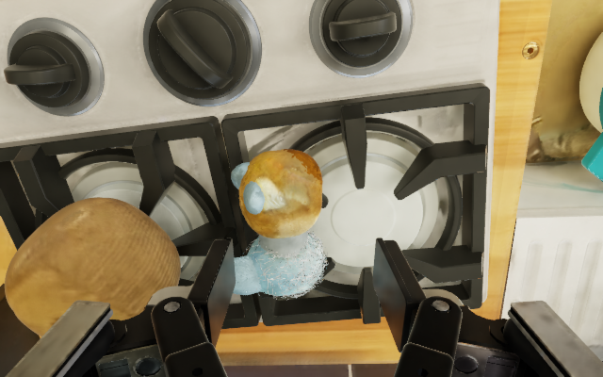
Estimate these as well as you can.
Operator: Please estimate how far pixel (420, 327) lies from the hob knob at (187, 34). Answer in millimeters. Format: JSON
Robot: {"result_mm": 162}
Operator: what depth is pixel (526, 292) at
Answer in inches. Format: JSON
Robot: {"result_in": 11.6}
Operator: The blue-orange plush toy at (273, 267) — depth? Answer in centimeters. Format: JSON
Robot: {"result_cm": 20.8}
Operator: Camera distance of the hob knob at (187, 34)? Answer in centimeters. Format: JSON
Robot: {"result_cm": 20.0}
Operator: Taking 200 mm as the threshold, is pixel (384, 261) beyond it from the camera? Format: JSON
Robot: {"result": false}
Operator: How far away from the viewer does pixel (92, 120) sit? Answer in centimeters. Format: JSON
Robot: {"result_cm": 23.8}
